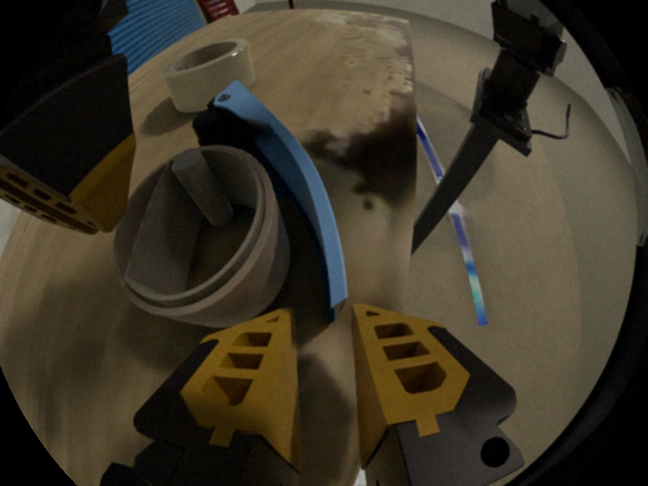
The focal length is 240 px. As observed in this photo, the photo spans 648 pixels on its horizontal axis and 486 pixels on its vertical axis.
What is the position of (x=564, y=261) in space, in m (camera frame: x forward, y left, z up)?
(0.905, -1.432, -0.108)

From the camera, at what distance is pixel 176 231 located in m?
0.110

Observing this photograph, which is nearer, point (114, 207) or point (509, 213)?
point (114, 207)

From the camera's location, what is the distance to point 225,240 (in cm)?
13.8

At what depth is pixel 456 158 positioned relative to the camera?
13.27 inches

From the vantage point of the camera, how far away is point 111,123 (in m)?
0.051

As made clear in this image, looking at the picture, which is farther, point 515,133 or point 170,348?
point 515,133

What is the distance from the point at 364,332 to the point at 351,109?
0.197 metres

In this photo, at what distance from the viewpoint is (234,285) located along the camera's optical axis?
76mm

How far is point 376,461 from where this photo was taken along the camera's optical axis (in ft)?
0.132

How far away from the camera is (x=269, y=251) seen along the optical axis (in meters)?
0.089

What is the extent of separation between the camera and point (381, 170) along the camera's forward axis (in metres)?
0.161

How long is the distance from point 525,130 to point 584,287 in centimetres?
159.8

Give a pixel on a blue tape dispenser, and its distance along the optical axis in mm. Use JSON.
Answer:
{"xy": [198, 172], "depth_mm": 98}

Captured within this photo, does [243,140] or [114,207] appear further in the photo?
[243,140]

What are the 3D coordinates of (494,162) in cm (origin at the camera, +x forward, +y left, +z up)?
(119.7, -108.8, 51.5)

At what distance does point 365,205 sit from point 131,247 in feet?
0.452

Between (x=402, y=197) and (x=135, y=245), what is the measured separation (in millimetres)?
153
